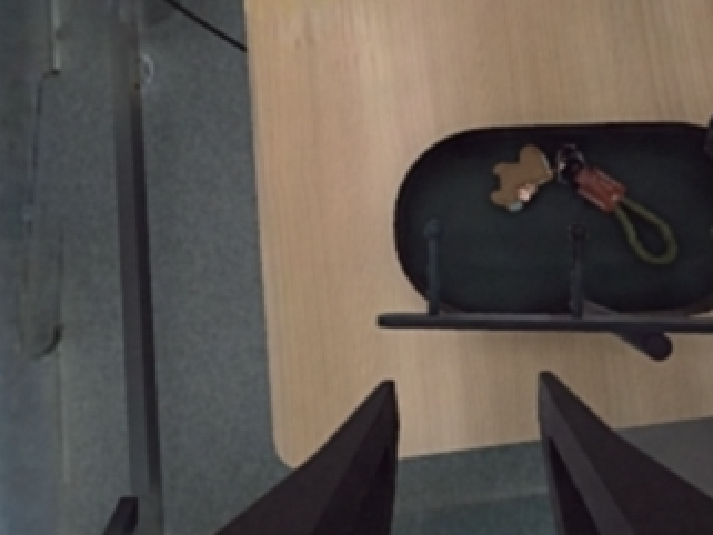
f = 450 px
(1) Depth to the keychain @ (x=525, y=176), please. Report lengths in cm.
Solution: 35.2 centimeters.
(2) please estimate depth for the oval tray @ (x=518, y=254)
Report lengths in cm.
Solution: 36.2 centimeters.
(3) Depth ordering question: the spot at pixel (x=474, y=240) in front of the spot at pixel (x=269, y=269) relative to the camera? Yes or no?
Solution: Yes.
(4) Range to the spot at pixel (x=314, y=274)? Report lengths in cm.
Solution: 42.6 centimeters.
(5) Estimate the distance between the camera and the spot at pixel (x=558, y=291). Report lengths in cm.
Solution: 35.3 centimeters.
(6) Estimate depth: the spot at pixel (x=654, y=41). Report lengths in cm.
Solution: 35.5 centimeters.
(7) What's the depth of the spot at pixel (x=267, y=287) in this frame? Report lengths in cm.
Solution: 43.6 centimeters.
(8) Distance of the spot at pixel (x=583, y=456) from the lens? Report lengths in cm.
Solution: 6.8 centimeters.
